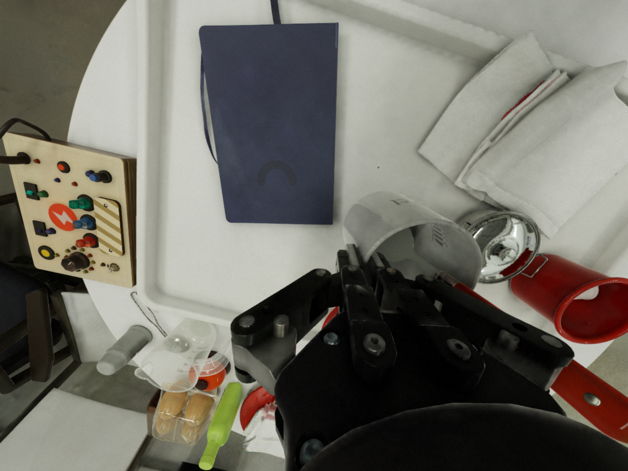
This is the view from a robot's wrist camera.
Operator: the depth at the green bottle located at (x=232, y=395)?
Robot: 41.3 centimetres
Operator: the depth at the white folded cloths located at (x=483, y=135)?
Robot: 26.3 centimetres
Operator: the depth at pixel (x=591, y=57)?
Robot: 24.0 centimetres
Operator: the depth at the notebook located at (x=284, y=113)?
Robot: 24.8 centimetres
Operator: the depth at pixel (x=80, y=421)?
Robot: 82.1 centimetres
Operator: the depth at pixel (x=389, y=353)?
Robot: 6.4 centimetres
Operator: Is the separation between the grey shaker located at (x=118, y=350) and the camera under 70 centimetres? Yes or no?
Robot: Yes
